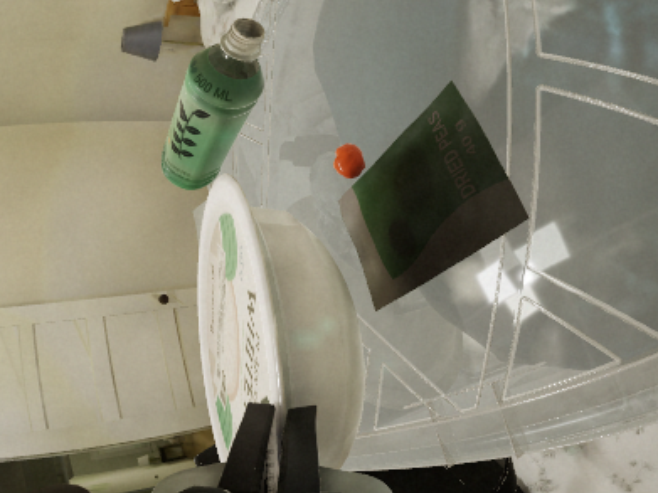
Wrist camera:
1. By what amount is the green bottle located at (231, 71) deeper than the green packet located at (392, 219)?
It's 9.5 centimetres farther away.
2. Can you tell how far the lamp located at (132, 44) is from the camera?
It's about 148.2 centimetres away.
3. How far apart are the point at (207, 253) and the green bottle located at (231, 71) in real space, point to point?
They're about 16.7 centimetres apart.
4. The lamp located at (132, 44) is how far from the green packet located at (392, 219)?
Approximately 180.0 centimetres.
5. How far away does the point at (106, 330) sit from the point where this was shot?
About 170.8 centimetres.
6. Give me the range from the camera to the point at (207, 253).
Its depth is about 18.1 centimetres.
